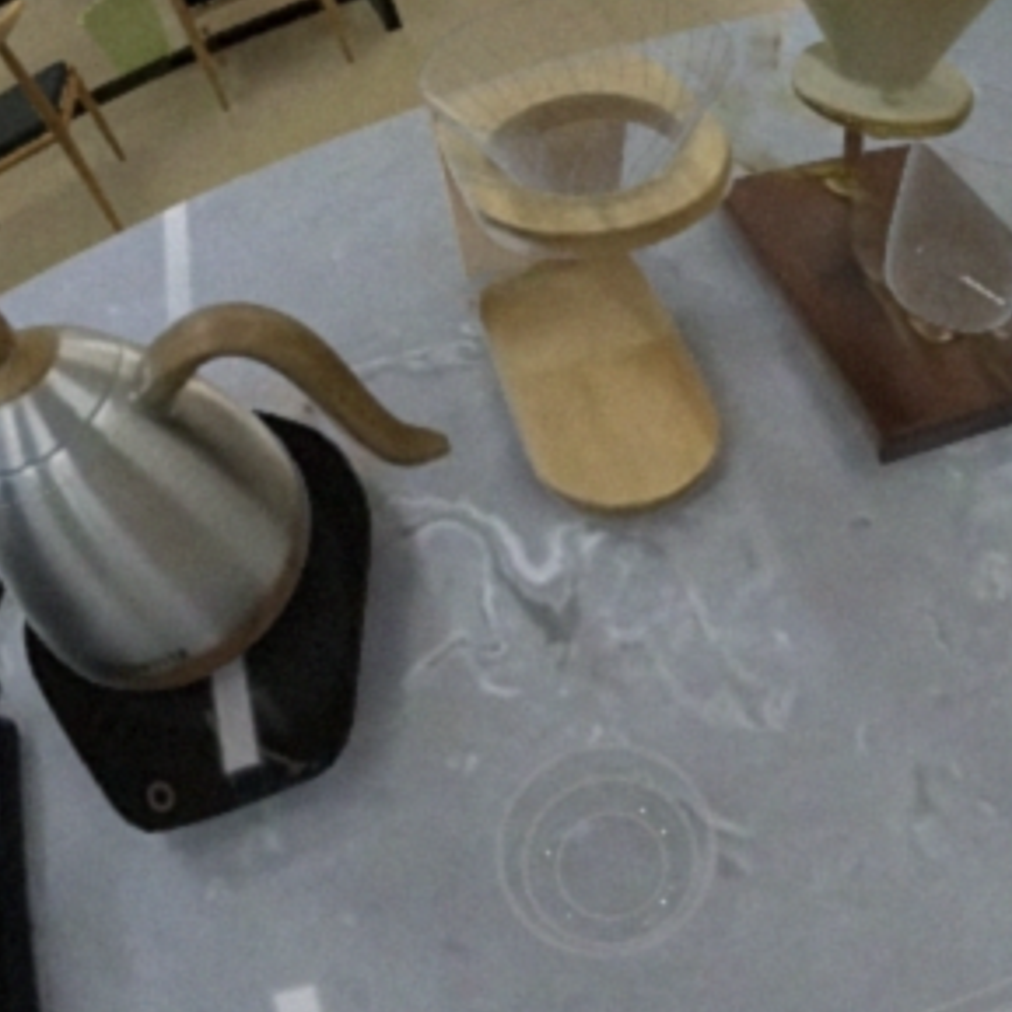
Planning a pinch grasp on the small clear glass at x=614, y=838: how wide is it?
8.4 centimetres
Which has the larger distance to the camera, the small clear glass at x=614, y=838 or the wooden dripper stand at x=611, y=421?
the wooden dripper stand
